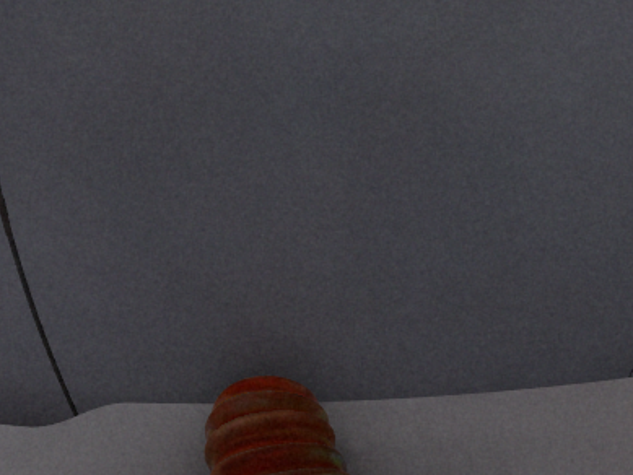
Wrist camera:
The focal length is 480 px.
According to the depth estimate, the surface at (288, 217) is 8.6 inches from the camera.
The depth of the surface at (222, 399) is 9.0 inches.
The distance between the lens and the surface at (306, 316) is 9.6 inches.
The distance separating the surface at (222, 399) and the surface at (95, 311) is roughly 3.3 inches.
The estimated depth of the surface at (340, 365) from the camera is 10.2 inches.
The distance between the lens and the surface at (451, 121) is 7.9 inches.
